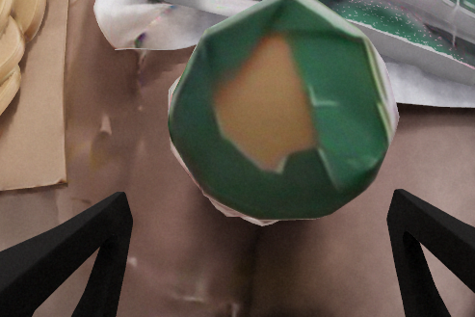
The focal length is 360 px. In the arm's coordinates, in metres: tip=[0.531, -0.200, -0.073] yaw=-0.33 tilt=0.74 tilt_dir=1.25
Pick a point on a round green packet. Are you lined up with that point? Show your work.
Round green packet: at (323, 139)
Spot straight below the gripper: (260, 208)
Gap right in the image ≈ 0.026 m
Gap up in the image ≈ 0.027 m
Image right, in the arm's axes = (cos(yaw), sin(yaw)) = (cos(-0.33), sin(-0.33)) = (0.946, -0.324)
Image up, in the arm's axes = (-sin(yaw), cos(yaw)) = (0.324, 0.946)
Move = gap right × image right + gap up × image up = 0.026 × (0.946, -0.324) + 0.027 × (0.324, 0.946) = (0.033, 0.017) m
Goal = tip + move = (0.531, -0.200) + (0.033, 0.017) = (0.564, -0.183) m
Length of the move = √(0.033² + 0.017²) = 0.037 m
Lined up (within 0.02 m)? 0.037 ≥ 0.02, so no
